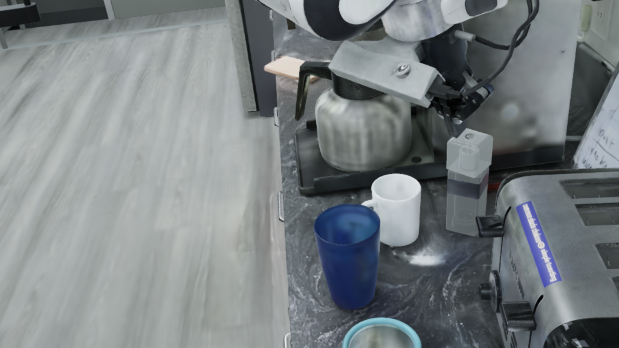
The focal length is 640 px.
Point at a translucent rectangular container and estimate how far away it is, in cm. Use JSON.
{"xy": [465, 189], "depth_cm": 90.5}
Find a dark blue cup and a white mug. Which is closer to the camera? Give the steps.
Dark blue cup: at (358, 260), depth ≈ 78.2 cm
White mug: at (390, 202), depth ≈ 89.6 cm
Compare the depths: 78.2 < 89.6
Closer: dark blue cup
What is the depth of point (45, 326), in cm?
211.4
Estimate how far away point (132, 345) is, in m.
2.004
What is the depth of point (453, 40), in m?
0.675
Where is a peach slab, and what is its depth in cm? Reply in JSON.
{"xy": [280, 67], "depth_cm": 152.0}
